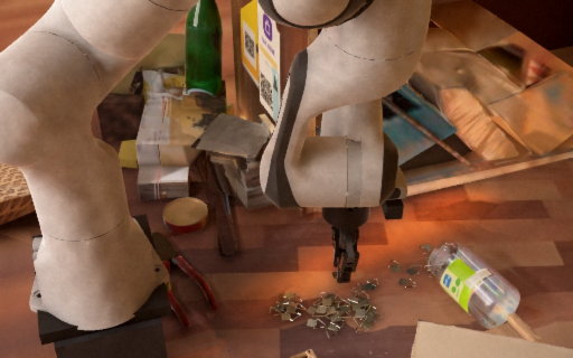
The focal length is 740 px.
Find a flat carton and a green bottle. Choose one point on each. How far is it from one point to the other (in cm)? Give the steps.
Flat carton: at (155, 118), depth ≈ 148.1 cm
Green bottle: at (197, 33), depth ≈ 142.0 cm
Offset across the image ≈ 18.3 cm
Depth offset = 148.1 - 142.0 = 6.1 cm
Total distance = √(offset across the image² + depth offset²) = √(18.3² + 6.1²) = 19.3 cm
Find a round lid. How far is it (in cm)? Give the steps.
Position in the image: (191, 217)
Opposite edges: (163, 215), (207, 215)
Size in pixels = 207 - 163 = 44 px
Real size ≈ 8.0 cm
Distance from the camera = focal length · real size / size in pixels = 740 · 8.0 / 44 = 134.5 cm
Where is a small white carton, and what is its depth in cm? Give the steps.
Position in the image: (149, 178)
Opposite edges: (136, 182), (190, 179)
Size in pixels = √((190 - 136)² + (182 - 179)²) = 54 px
Real size ≈ 9.9 cm
Distance from the camera = focal length · real size / size in pixels = 740 · 9.9 / 54 = 135.7 cm
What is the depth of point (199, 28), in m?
1.416
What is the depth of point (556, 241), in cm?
130.1
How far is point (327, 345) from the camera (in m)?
1.117
